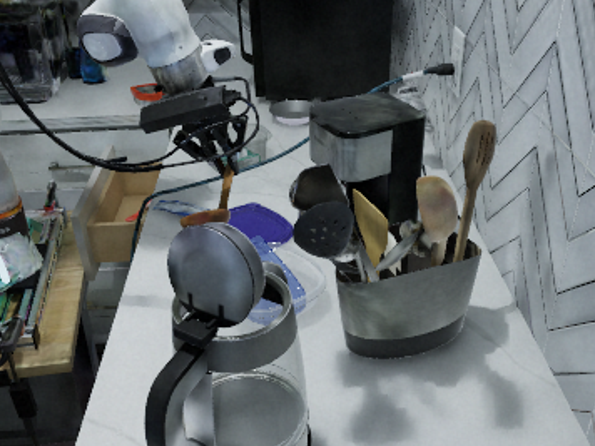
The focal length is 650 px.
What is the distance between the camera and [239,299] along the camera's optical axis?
0.609 metres

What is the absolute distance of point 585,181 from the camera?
0.777m

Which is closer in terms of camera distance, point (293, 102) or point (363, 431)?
point (363, 431)

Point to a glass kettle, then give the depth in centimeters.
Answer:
(208, 385), 64.3 centimeters

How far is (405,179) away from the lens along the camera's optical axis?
1.073 meters

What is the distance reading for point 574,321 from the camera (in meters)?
0.821

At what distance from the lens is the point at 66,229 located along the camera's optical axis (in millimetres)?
1628

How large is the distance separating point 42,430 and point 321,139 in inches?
58.39

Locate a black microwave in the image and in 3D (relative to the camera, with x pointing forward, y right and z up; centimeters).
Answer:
(343, 44), at (172.6, 12.1, 47.1)

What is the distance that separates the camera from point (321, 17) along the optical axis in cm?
168.5

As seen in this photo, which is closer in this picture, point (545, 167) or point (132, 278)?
point (545, 167)

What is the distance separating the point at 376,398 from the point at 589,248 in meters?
0.327

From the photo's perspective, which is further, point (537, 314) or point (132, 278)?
point (132, 278)

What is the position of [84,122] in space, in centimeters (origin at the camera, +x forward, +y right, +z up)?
(178.3, -58.6, 27.5)

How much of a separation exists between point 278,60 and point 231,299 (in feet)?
4.039

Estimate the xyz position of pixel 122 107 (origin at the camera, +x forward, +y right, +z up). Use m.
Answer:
(1.825, -0.491, 0.323)

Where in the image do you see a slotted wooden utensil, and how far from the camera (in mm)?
[473,146], 883 mm

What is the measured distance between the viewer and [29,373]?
1.211 m

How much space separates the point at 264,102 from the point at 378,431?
1191 millimetres

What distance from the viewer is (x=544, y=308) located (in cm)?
91.4
